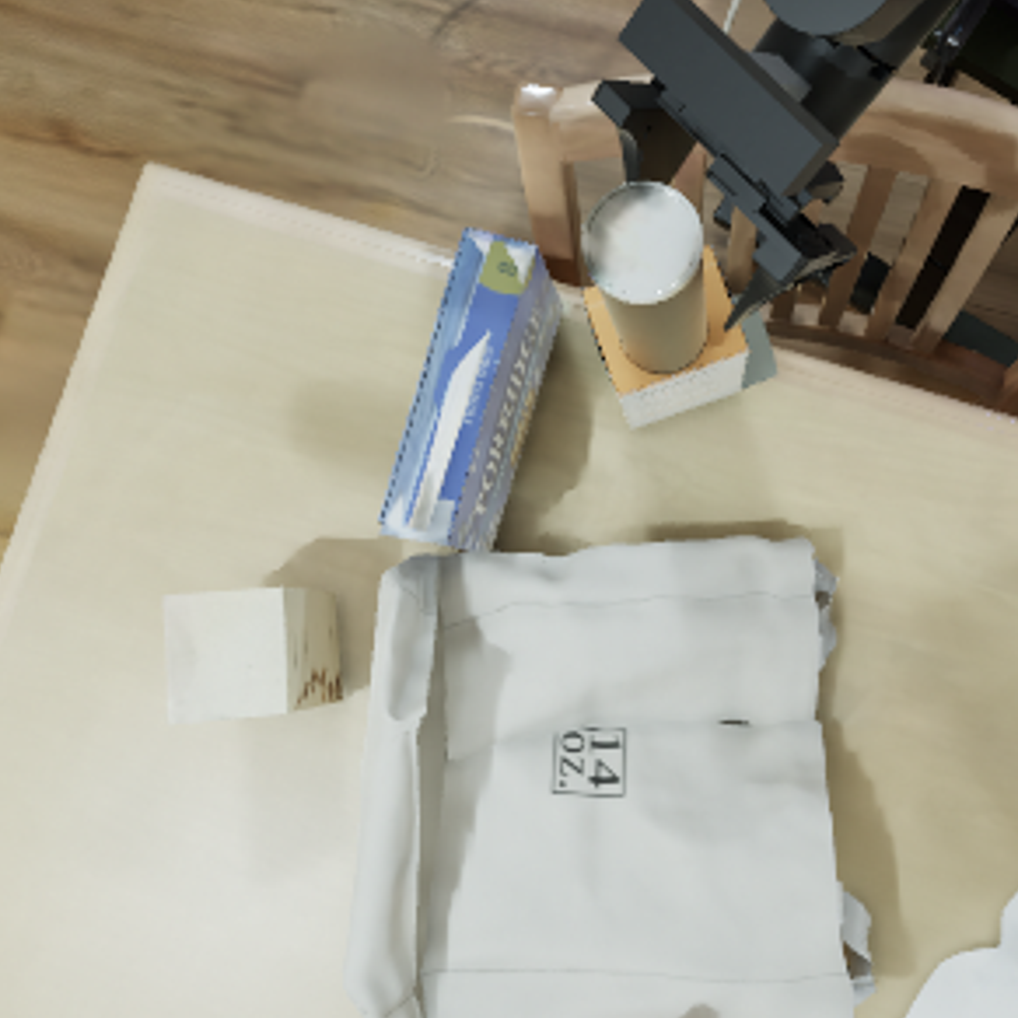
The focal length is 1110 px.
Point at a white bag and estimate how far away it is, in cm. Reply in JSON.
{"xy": [550, 883], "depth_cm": 70.4}
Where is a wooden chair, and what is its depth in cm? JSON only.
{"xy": [984, 127], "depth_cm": 71.0}
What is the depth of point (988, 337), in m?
1.472
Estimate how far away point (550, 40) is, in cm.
162.9
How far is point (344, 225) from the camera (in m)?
0.837
